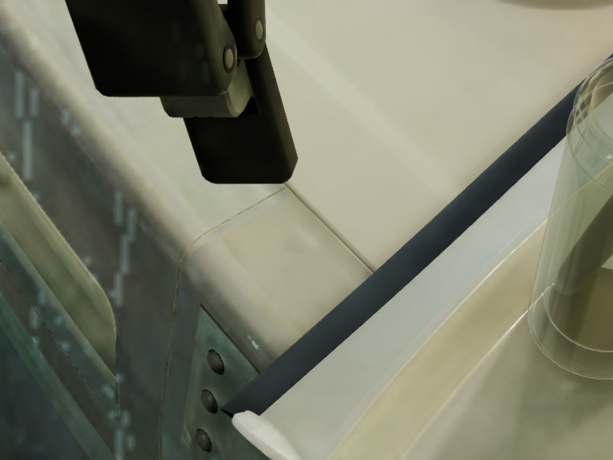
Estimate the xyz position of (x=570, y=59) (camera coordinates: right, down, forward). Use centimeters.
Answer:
(9.6, -6.2, 66.1)

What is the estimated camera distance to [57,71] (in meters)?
0.652

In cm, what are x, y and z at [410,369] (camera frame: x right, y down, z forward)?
(3.2, 4.2, 55.2)

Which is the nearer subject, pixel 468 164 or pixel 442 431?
pixel 442 431

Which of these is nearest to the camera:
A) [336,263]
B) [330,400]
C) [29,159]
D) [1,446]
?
[330,400]

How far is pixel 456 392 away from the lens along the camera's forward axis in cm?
55.9

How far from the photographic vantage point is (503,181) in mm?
611

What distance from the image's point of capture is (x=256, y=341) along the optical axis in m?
0.581

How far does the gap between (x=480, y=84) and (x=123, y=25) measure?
31.6 centimetres

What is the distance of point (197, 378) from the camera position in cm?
62.2

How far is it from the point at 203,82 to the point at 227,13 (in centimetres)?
2.5

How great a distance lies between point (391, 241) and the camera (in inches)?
23.68

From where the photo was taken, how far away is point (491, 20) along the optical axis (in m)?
0.673

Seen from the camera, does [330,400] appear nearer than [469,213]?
Yes

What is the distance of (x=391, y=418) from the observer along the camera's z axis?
1.787 ft

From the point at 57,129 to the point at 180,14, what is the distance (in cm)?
31.4

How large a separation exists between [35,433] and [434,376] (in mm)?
286

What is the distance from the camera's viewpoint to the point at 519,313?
579 mm

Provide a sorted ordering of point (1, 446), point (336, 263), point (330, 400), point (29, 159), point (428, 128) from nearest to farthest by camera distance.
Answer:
point (330, 400)
point (336, 263)
point (428, 128)
point (29, 159)
point (1, 446)

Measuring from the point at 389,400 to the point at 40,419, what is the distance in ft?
0.925

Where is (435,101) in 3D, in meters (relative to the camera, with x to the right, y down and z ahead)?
(0.046, -0.046, 0.646)

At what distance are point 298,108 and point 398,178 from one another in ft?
0.155
